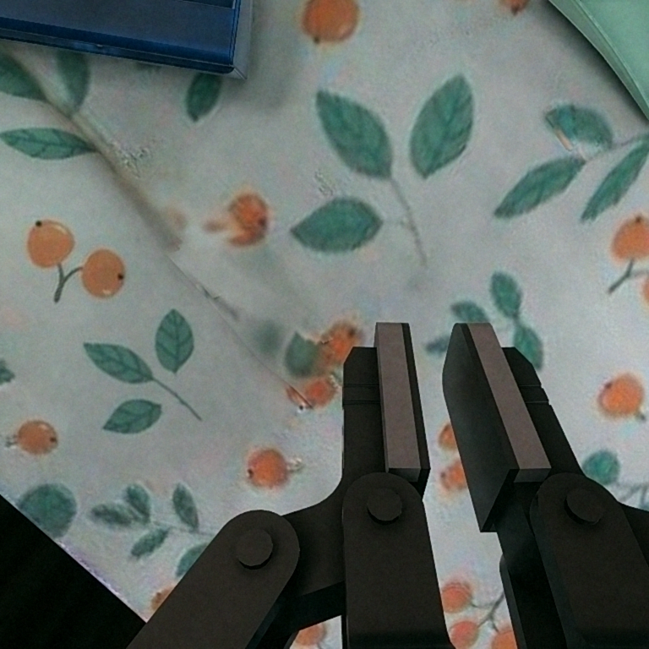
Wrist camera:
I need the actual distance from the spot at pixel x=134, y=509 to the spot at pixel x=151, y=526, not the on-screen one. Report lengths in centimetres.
The estimated distance from the spot at pixel x=151, y=526 to the spot at pixel x=134, y=509 is 1.4 cm.

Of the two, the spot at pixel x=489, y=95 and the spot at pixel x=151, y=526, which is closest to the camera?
Depth-wise, of the spot at pixel x=489, y=95 and the spot at pixel x=151, y=526, the nearer is the spot at pixel x=489, y=95.

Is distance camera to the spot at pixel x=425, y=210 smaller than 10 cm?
no

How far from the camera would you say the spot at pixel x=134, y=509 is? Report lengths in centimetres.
The z-distance from the camera to the spot at pixel x=134, y=509 is 27.5 cm.

